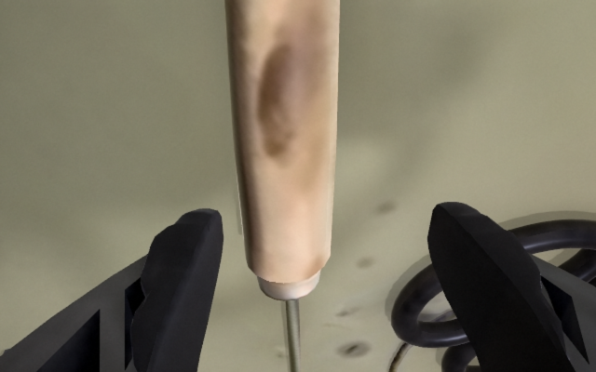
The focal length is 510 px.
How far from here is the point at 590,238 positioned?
0.151 meters

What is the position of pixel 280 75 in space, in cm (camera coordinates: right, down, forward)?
(-0.3, -2.1, 9.8)

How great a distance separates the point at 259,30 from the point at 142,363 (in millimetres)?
63

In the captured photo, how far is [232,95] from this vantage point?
4.24 inches

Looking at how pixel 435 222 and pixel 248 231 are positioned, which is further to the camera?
pixel 248 231

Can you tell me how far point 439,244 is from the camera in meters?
0.086

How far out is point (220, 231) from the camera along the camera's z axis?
8.7 cm

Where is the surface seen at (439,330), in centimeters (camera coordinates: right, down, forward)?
(4.8, 5.0, 17.6)

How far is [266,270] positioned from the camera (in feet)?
0.433

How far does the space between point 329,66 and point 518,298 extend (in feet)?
0.190

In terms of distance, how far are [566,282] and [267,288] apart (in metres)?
0.088

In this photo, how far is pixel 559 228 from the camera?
151 millimetres

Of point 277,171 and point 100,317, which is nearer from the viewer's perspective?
point 100,317

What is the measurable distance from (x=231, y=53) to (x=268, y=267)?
5.6 centimetres

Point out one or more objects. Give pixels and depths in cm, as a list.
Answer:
- wooden handled awl (293,171): 11.2 cm

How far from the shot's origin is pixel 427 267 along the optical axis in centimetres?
16.1

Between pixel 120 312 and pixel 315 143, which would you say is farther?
pixel 315 143

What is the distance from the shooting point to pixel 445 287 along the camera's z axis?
0.085 meters
